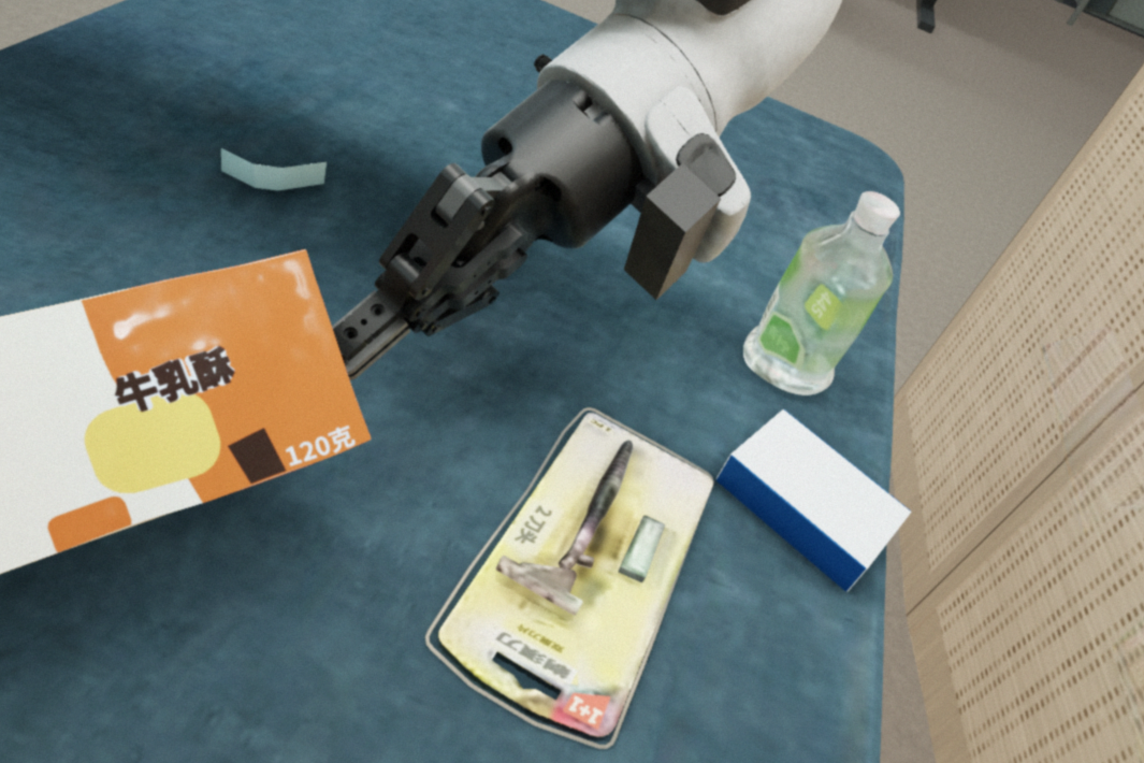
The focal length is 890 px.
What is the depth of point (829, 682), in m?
0.472
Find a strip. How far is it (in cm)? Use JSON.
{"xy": [240, 169], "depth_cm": 61.5}
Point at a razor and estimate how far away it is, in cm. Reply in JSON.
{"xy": [624, 498], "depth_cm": 51.5}
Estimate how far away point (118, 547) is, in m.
0.406
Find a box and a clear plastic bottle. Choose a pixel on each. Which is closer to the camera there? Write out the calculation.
Box: at (99, 406), depth ≈ 32.7 cm
Clear plastic bottle: at (819, 322), depth ≈ 59.3 cm
Depths: 32.7 < 59.3
Closer to the camera: box
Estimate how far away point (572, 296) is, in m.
0.643
